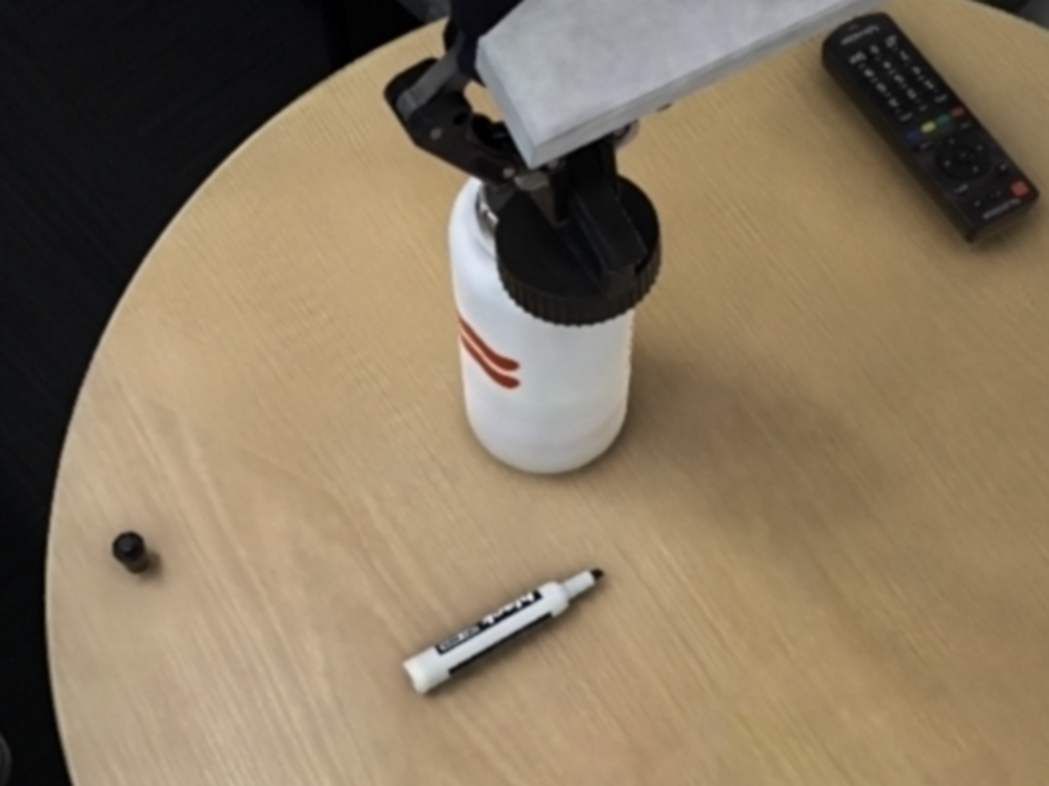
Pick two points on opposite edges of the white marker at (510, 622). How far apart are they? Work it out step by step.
Physical size: about 11.7 cm
Edges: (410, 679), (602, 572)
Size in pixels = sqrt((602 - 410)^2 + (679 - 572)^2) = 220 px
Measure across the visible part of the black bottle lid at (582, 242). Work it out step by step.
Physical size: about 7.1 cm
Edges: (508, 298), (646, 195)
Size in pixels = sqrt((646 - 508)^2 + (298 - 195)^2) = 172 px
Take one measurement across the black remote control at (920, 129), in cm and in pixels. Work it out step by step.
Physical size: about 5.0 cm
Edges: (893, 152), (960, 97)
Size in pixels = sqrt((960 - 893)^2 + (152 - 97)^2) = 87 px
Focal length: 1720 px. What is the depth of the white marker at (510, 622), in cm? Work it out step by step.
Depth = focal length * physical size / size in pixels = 1720 * 11.7 / 220 = 91.5 cm
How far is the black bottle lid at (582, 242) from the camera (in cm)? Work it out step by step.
Depth = focal length * physical size / size in pixels = 1720 * 7.1 / 172 = 71.0 cm
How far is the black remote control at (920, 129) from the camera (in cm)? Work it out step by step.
Depth = focal length * physical size / size in pixels = 1720 * 5.0 / 87 = 98.9 cm
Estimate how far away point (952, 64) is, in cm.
105.9
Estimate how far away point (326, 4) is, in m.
1.717
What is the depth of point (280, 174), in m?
1.064
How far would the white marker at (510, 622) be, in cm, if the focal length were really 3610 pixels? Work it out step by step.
Depth = focal length * physical size / size in pixels = 3610 * 11.7 / 220 = 192.0 cm
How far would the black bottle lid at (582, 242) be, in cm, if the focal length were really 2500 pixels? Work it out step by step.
Depth = focal length * physical size / size in pixels = 2500 * 7.1 / 172 = 103.2 cm
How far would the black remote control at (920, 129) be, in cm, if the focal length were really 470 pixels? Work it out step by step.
Depth = focal length * physical size / size in pixels = 470 * 5.0 / 87 = 27.0 cm
